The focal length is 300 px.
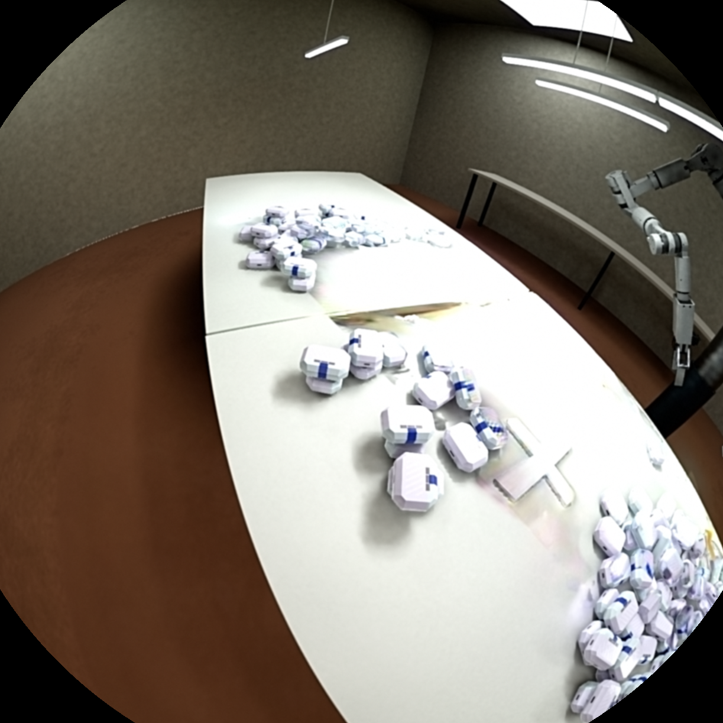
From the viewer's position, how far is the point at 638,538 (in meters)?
0.224

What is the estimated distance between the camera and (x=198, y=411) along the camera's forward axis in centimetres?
108.8

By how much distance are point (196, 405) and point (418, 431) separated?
1.110 metres

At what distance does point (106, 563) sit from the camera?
0.582 meters

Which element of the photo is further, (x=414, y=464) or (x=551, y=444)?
(x=551, y=444)

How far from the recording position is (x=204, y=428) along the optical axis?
3.424ft

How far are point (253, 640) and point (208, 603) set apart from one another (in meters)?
0.185

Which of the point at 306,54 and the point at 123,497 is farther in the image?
the point at 123,497

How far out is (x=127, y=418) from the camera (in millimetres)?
980

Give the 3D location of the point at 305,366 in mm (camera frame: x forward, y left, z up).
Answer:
(338, 65, -6)

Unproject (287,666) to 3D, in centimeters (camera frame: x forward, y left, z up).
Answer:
(53.0, 22.3, -92.2)

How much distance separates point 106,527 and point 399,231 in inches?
54.50

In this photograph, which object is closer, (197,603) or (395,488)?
(395,488)

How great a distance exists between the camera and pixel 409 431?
0.297 metres

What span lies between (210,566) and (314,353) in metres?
0.878

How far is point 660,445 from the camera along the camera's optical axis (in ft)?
1.159

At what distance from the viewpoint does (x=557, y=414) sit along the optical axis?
39.5 centimetres
